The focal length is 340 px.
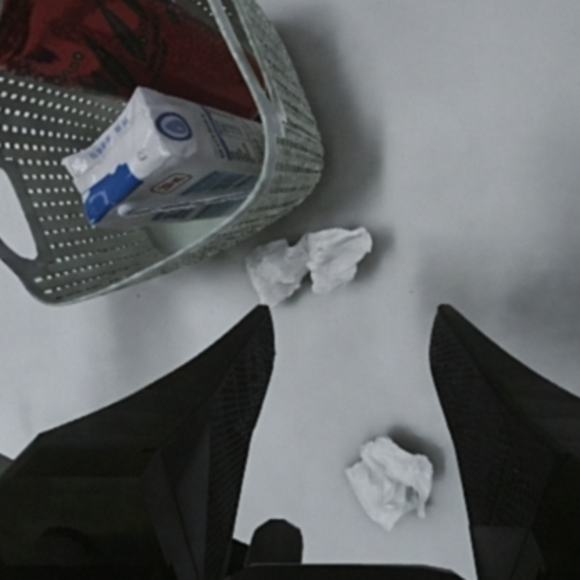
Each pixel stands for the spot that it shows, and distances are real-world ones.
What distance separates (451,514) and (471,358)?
22.5 cm

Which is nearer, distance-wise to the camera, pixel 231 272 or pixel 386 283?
pixel 386 283

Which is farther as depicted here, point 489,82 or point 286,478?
point 286,478

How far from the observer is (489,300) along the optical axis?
0.192m

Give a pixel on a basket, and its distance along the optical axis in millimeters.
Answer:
(262, 211), 173 millimeters

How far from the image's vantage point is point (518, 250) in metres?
0.177

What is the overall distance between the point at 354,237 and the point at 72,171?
146 millimetres

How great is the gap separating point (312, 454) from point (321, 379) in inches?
2.59

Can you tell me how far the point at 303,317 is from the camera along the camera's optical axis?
0.264 meters

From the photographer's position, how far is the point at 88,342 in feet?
1.339

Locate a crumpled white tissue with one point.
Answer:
[387, 471]

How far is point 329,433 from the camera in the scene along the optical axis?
0.279 m

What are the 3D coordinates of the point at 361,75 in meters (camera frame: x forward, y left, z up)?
(0.195, -0.046, 0.137)

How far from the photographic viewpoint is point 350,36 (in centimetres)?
19.2

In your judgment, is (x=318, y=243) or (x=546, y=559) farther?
(x=318, y=243)

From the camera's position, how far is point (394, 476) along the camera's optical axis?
24.1 cm

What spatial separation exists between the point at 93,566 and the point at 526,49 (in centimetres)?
24.3

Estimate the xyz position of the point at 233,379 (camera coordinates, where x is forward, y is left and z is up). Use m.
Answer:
(0.090, 0.012, -0.020)

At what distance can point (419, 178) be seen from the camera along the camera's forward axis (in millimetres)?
194
